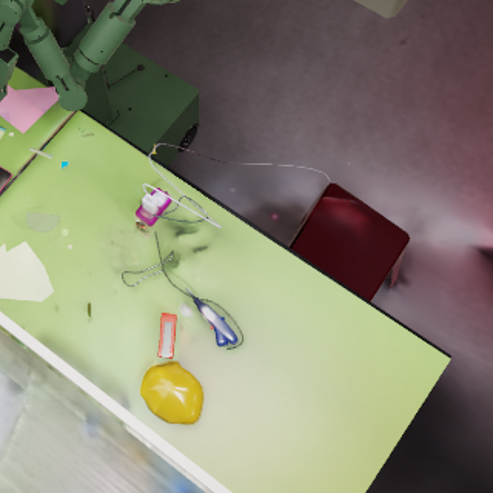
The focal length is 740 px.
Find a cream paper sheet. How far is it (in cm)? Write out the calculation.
Location: (8, 268)
Edge pixels: (13, 248), (22, 300)
Span in the image = sqrt((22 - 13)^2 + (300 - 248)^2) = 53 px
Actual span ≈ 14.9 cm
Depth = focal length * actual span / span in the image = 740 * 14.9 / 53 = 208.0 cm
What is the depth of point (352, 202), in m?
2.439
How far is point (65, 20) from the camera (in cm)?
213.1
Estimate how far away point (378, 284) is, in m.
2.331
